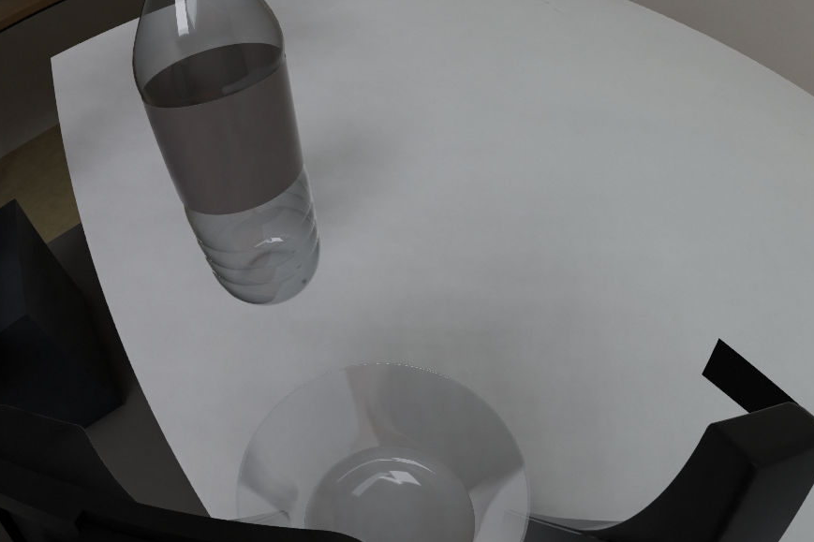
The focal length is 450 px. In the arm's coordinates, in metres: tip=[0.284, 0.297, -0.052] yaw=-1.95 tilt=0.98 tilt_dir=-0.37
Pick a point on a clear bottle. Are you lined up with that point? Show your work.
Clear bottle: at (266, 235)
Where the gripper would land if it went straight down: (396, 526)
Offset right in the picture ≈ -0.051 m
Offset up in the picture ≈ 0.103 m
Picture right, in the arm's axes = (cos(yaw), sin(yaw)) = (cos(-1.95), sin(-1.95)) = (-0.370, -0.929)
Picture up, in the arm's axes = (-sin(yaw), cos(yaw)) = (0.929, -0.370)
Move = offset right × picture right + offset up × picture up = -0.051 × (-0.370, -0.929) + 0.103 × (0.929, -0.370) = (0.115, 0.009) m
Goal = tip + move = (0.284, 0.297) + (0.115, 0.009) = (0.399, 0.306) m
Distance to move = √(0.115² + 0.009²) = 0.115 m
Lined up (within 0.02 m)? 0.115 ≥ 0.02, so no
